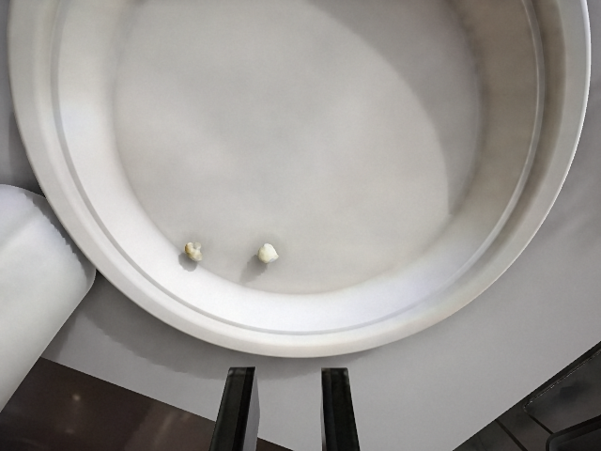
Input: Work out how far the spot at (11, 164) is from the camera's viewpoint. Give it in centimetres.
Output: 15.9 centimetres
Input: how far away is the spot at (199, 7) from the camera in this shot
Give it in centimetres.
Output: 13.1 centimetres
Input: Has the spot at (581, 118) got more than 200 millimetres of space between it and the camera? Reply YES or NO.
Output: NO
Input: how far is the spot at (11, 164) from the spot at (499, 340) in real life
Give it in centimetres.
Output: 27.9 centimetres
